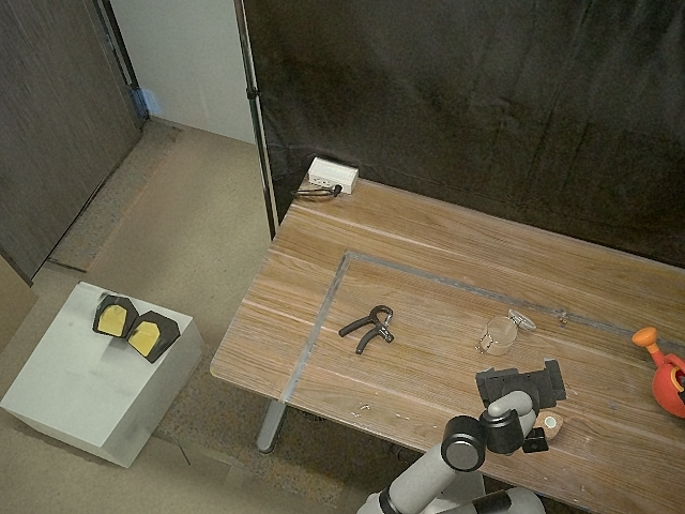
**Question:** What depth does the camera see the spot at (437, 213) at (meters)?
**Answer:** 1.78 metres

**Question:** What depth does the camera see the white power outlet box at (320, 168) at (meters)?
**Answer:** 1.81 metres

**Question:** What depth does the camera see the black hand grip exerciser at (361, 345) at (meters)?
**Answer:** 1.53 metres

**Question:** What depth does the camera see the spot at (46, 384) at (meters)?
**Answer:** 2.06 metres

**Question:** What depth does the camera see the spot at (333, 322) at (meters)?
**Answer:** 1.59 metres

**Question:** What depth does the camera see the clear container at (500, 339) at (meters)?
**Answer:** 1.57 metres

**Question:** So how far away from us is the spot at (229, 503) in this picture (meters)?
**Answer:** 2.17 metres

